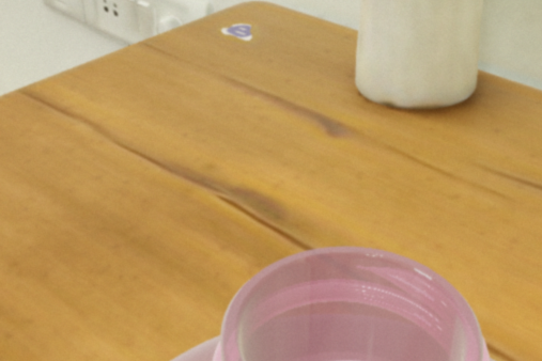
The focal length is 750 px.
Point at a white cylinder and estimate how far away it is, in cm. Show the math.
Position in the image: (427, 0)
Edge pixels: (359, 21), (479, 30)
Size in the image = √((479 - 359)² + (30 - 21)²) = 120 px
Actual size ≈ 7.8 cm
Depth = focal length · actual size / size in the image = 750 · 7.8 / 120 = 48.8 cm
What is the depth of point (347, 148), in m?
0.46
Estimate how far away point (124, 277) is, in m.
0.36
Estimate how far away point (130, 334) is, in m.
0.33
